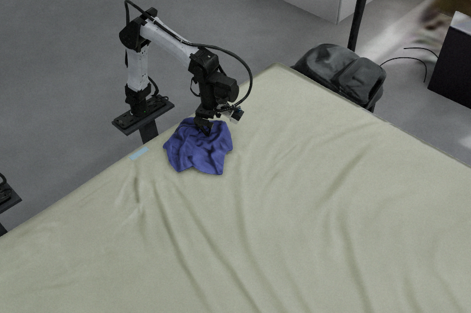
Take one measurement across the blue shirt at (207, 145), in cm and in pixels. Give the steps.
Actual size ≈ 23.8 cm
Endpoints: (165, 142), (232, 148)
Size in the image = √((232 - 165)² + (148 - 142)²) = 67 px
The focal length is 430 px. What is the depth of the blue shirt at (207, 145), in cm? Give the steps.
Distance = focal length × actual size / size in the image = 430 × 23.8 / 67 = 152.7 cm
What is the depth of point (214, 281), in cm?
118.8
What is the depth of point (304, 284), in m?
1.188
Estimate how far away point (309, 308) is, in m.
1.142
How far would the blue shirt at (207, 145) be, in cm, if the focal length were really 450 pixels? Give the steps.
Distance = focal length × actual size / size in the image = 450 × 23.8 / 67 = 159.9 cm
